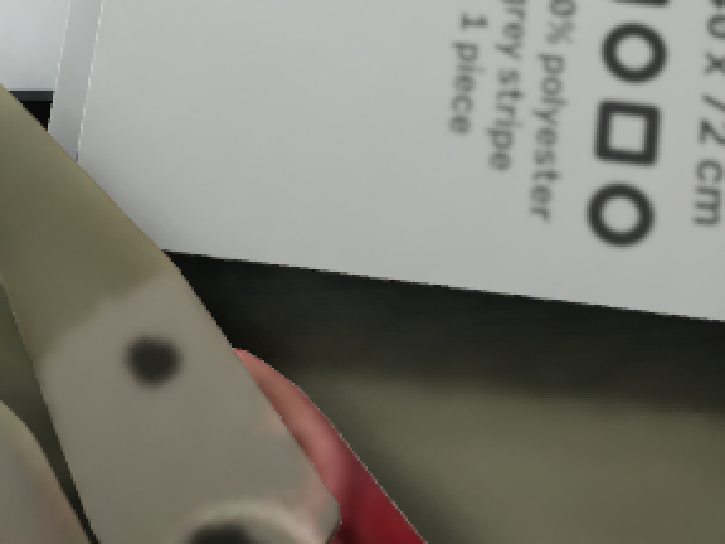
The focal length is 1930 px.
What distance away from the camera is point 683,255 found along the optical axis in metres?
0.127

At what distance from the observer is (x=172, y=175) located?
0.127m

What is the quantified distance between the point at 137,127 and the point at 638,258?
3.4cm

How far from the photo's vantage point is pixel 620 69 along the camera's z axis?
13.1cm

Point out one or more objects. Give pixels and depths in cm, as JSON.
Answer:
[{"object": "small white printed label", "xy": [373, 28], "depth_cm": 13.1}]

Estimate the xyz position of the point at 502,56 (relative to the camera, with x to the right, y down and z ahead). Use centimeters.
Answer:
(0.9, -1.4, 13.1)

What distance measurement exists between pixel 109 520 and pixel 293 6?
1.48 inches

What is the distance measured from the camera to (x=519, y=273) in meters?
0.126

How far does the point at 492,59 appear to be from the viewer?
0.130 meters

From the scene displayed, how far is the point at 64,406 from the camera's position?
0.389 ft

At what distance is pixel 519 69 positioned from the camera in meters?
0.130

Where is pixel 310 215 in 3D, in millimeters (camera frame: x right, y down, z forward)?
(-3, -4, 126)

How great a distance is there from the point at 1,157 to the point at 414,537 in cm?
3.6

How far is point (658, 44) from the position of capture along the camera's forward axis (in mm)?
131
